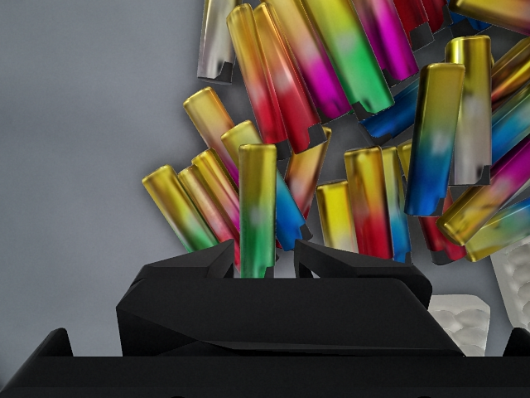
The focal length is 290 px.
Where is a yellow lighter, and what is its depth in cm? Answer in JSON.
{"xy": [331, 200], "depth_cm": 17.9}
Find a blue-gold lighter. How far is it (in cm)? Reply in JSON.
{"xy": [433, 158], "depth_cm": 15.4}
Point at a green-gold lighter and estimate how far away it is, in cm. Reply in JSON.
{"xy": [330, 14], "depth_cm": 14.7}
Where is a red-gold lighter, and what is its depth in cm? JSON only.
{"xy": [369, 225], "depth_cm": 17.6}
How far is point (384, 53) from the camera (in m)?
0.153
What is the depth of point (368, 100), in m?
0.155
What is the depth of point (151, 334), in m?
0.063
